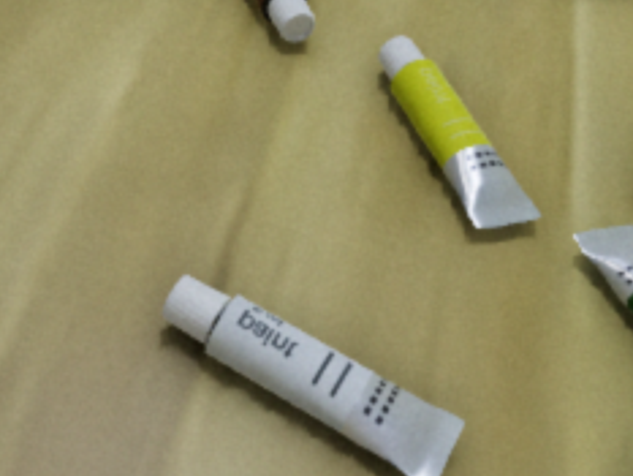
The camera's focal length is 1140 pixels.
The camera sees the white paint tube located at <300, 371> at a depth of 0.225 metres.
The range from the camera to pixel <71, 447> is 0.213 metres.
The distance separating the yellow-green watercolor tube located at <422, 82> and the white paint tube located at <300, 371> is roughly 0.104 metres.
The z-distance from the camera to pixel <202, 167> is 0.275 metres.
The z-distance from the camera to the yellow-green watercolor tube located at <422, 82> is 0.299 metres.
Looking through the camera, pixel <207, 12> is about 0.319 metres away.
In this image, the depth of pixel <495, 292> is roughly 0.270 metres.
